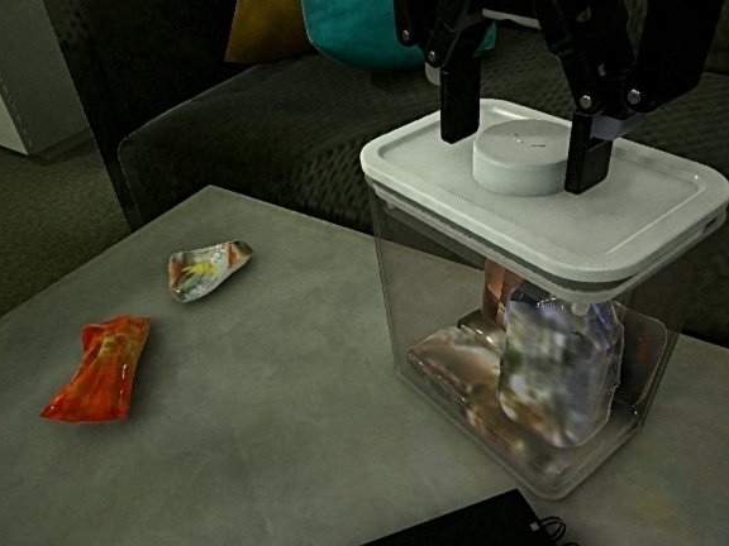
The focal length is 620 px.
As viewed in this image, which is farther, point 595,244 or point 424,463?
point 424,463

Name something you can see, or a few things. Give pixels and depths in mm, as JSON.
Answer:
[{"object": "snack wrapper", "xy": [205, 276], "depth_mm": 501}, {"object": "orange snack bag", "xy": [91, 386], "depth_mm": 404}]

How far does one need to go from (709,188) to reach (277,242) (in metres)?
0.371

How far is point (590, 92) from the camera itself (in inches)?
9.19

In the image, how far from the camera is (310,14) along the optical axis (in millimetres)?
800

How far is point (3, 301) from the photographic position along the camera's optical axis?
1.282m

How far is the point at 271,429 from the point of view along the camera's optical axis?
397mm

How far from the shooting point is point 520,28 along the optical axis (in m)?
0.988

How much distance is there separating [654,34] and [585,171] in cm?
6.5

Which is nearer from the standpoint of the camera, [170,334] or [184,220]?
[170,334]

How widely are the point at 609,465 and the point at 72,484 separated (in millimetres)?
319

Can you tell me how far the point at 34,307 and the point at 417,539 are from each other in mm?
388

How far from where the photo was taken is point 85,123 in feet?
6.146

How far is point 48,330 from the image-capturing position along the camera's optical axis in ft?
1.624

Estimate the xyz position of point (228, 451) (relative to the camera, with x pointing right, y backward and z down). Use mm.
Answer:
(-85, -386, 112)

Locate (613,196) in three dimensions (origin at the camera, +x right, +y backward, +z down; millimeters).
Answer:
(109, -280, -34)

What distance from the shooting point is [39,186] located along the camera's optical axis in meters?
1.693

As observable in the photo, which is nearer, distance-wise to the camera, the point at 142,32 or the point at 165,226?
the point at 165,226
